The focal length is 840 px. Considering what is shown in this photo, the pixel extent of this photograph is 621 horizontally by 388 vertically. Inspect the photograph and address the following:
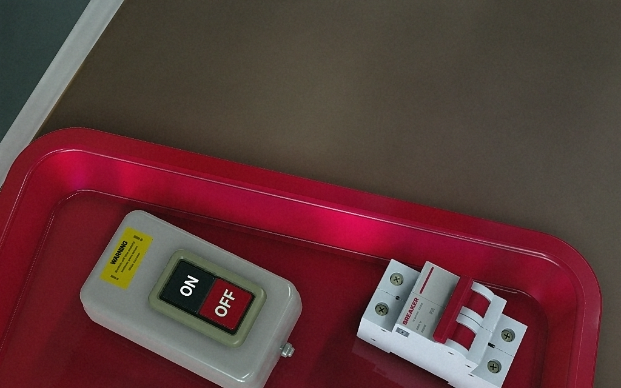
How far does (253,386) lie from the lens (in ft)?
1.39

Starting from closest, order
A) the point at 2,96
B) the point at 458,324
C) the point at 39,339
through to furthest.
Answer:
the point at 458,324 → the point at 39,339 → the point at 2,96

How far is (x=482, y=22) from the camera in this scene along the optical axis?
550 mm

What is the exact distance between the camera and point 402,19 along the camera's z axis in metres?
0.55

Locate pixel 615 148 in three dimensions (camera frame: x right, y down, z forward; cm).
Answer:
(18.7, -2.8, 51.8)

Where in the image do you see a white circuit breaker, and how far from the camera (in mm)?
(459, 341), 398 mm

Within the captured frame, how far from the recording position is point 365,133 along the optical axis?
1.704ft

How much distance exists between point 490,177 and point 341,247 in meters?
0.10

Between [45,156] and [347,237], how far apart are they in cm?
17.6

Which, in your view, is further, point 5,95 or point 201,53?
point 5,95

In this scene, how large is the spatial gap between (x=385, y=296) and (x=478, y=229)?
6.9cm

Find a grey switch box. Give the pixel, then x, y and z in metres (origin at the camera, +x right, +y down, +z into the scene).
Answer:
[227,305], at (-0.041, 0.056, 0.418)

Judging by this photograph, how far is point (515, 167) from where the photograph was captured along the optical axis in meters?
0.51

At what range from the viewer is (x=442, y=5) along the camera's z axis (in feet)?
1.82

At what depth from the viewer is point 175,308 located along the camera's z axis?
0.42 metres

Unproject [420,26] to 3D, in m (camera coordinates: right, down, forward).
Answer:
(0.072, -0.109, 0.548)

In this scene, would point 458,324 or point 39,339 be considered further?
point 39,339

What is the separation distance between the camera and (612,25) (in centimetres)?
55.0

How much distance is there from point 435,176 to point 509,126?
0.06m
